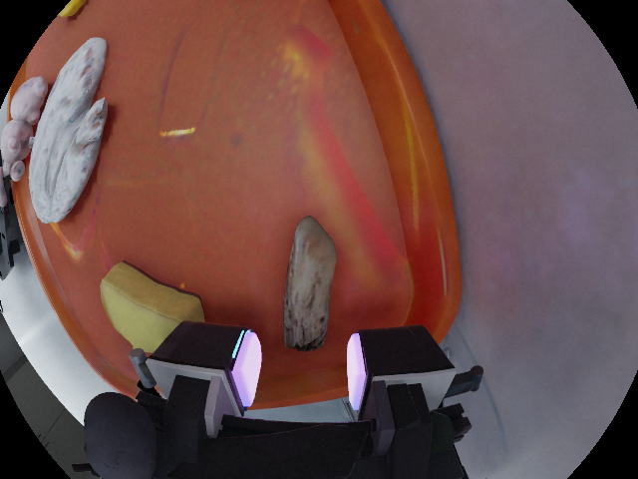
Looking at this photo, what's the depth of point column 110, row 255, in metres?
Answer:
0.106 metres
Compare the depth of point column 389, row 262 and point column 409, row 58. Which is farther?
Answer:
point column 389, row 262
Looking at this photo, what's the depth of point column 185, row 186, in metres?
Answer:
0.096 metres
